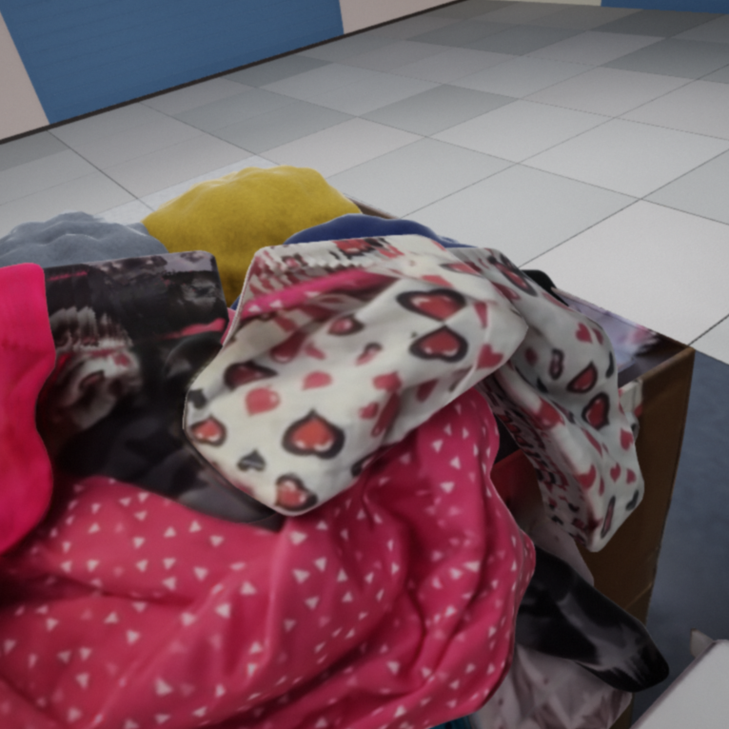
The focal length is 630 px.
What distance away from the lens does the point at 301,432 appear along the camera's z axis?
9.49 inches

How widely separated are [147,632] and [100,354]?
0.143m

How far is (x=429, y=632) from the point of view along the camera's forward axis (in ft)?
0.890

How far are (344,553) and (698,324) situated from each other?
5.150ft

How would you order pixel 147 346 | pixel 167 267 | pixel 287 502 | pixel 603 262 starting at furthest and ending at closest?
pixel 603 262 → pixel 167 267 → pixel 147 346 → pixel 287 502

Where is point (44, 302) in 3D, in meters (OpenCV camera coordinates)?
(-0.163, -0.032, 0.323)

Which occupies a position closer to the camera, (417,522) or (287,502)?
(287,502)

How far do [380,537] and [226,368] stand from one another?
9.7 cm

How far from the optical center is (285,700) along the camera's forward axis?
256mm

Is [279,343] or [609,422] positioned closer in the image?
[279,343]

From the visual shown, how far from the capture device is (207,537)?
27.4 centimetres

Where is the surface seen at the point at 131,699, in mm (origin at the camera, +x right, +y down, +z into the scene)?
(-86, 124, 234)

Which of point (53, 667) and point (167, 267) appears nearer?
point (53, 667)

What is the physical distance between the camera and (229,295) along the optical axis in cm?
55.5

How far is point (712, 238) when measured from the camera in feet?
6.136

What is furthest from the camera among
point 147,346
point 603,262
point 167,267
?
point 603,262

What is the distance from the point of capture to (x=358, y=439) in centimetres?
24.1

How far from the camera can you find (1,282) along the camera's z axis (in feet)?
1.126

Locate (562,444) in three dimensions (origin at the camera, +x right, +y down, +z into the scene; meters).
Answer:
(0.087, 0.035, 0.278)

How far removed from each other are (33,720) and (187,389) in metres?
0.140

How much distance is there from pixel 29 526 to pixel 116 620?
0.056 meters

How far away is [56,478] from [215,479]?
0.279 ft

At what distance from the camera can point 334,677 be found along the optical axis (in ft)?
0.858
